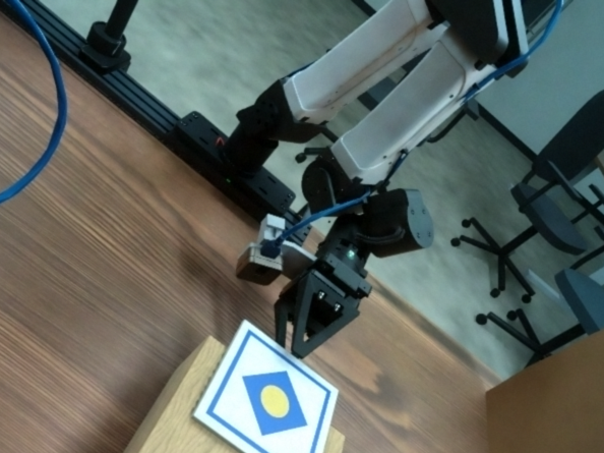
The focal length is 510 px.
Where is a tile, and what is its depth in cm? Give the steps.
Position in the image: (264, 377)
Opposite edges: (217, 368), (324, 445)
Size in pixels = sqrt((324 - 217)^2 + (445 - 368)^2) = 132 px
Actual size: about 11.9 cm
Depth = focal length * actual size / size in pixels = 510 * 11.9 / 132 = 46.0 cm
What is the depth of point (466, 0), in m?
0.461
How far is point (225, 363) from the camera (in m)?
0.448
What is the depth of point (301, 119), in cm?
62.5
